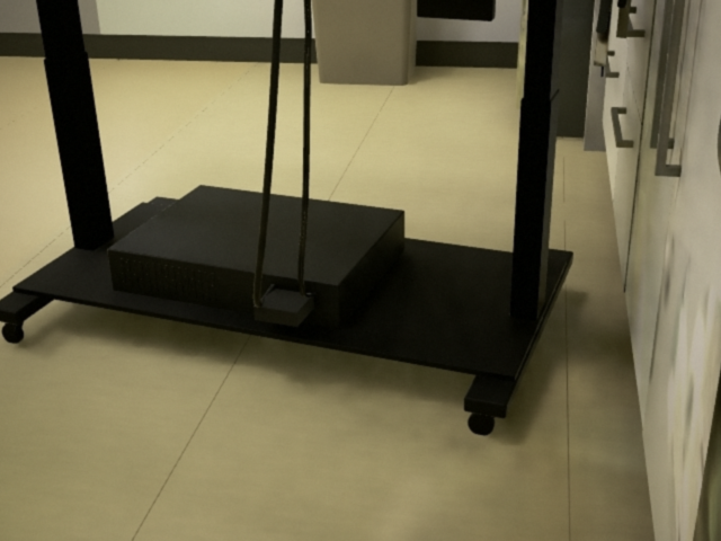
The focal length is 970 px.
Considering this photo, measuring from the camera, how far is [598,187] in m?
2.607

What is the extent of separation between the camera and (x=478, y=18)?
132.6cm

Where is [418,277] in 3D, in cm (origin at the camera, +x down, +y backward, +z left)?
(1.4, -191.2, -11.4)

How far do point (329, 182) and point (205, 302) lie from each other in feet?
3.115

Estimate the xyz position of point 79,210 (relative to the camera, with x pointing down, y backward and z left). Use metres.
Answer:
(-0.126, -2.026, 0.586)

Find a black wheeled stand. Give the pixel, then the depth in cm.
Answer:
(481, 329), 172.2 cm

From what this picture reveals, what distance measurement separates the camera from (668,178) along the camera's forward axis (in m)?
1.320

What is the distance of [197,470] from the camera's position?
5.011 feet

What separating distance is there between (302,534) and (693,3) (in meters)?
0.882

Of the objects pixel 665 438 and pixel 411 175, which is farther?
pixel 411 175

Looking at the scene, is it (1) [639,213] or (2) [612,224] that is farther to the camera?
(2) [612,224]

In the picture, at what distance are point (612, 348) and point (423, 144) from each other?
4.216 feet

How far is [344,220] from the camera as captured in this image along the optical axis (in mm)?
1950

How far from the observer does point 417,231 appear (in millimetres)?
2365

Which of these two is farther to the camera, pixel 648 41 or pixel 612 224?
pixel 612 224

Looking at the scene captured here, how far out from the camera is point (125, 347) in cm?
188.4

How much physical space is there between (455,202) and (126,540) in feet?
4.613

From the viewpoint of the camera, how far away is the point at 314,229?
6.275ft
